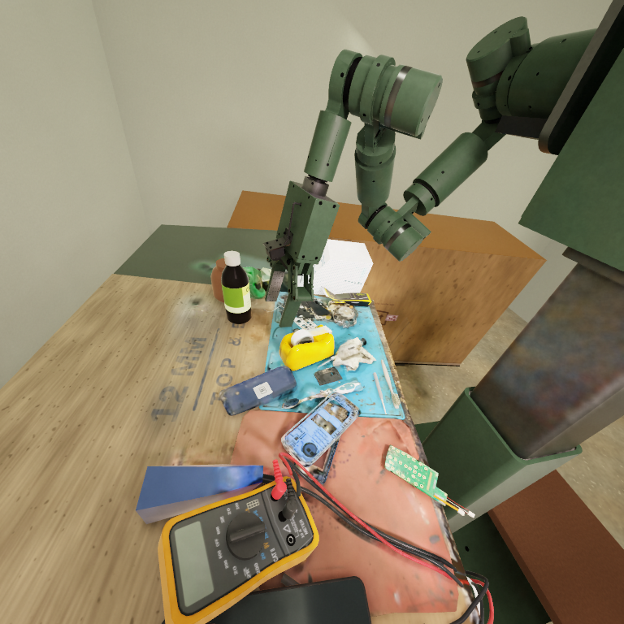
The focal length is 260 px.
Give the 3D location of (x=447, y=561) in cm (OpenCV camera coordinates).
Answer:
(15.7, 28.9, 30.7)

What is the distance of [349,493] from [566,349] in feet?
1.144

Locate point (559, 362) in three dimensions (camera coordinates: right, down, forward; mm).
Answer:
(341, 70, 364)

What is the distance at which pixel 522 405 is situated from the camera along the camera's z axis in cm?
41.3

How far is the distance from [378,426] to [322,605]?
8.81 inches

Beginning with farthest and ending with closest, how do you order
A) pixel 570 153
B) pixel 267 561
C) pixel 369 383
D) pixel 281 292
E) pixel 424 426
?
pixel 424 426 → pixel 281 292 → pixel 369 383 → pixel 570 153 → pixel 267 561

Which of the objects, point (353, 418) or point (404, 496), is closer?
point (404, 496)

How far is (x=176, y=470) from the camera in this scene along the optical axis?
297 millimetres

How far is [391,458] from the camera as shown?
384 mm

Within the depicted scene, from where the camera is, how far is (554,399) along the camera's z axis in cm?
37.1

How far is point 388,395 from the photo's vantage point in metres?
0.485

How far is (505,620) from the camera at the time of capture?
657 millimetres

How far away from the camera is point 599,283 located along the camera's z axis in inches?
12.64

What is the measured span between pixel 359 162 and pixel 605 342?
0.399 metres

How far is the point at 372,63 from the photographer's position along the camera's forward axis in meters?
0.286

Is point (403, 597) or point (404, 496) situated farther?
point (404, 496)

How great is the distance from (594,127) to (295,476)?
1.732 feet
